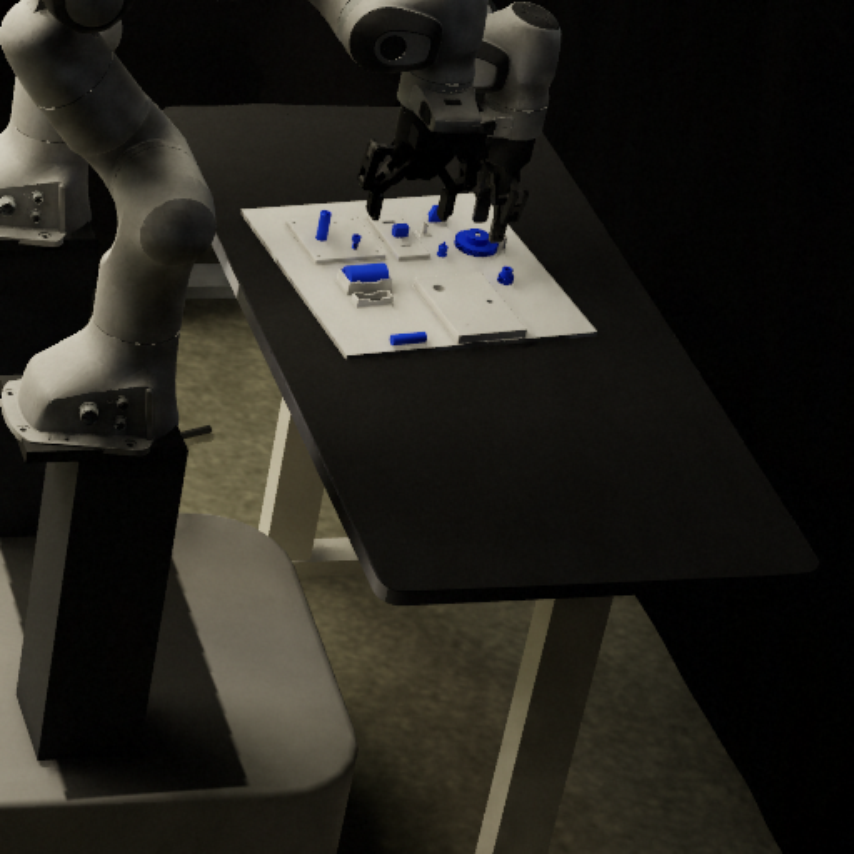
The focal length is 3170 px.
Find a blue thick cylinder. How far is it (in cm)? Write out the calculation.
Location: (367, 276)
Edge pixels: (345, 275), (388, 271)
Apparent size = √((388 - 345)² + (275 - 271)²) = 43 px
True size ≈ 6.1 cm
Distance from the camera = focal length × true size / apparent size = 3170 × 6.1 / 43 = 449.7 cm
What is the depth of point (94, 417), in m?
3.911
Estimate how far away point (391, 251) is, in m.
4.470
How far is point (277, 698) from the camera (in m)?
4.405
